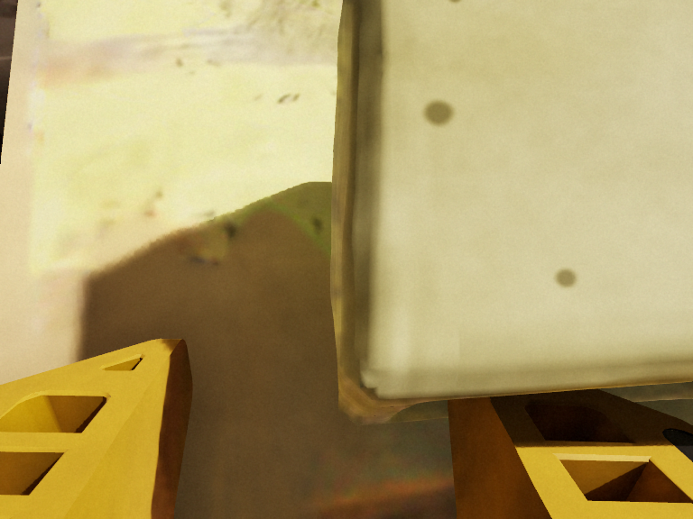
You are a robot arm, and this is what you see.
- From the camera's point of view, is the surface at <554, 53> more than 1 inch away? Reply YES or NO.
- YES.
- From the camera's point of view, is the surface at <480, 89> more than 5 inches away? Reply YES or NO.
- NO.
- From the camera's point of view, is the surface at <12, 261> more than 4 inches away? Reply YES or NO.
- YES.
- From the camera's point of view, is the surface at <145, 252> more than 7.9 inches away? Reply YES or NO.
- NO.
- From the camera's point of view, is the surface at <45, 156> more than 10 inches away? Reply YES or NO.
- NO.
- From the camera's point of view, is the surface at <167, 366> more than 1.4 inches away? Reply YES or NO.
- YES.
